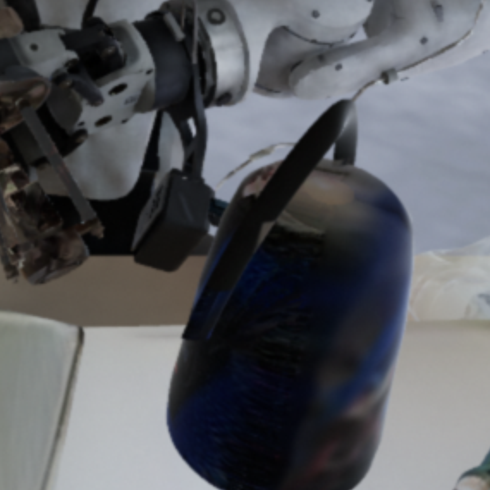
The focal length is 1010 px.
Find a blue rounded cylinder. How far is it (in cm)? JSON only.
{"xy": [238, 418], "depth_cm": 40.2}
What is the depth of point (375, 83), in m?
0.685
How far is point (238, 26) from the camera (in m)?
0.638
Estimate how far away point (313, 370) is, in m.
0.384
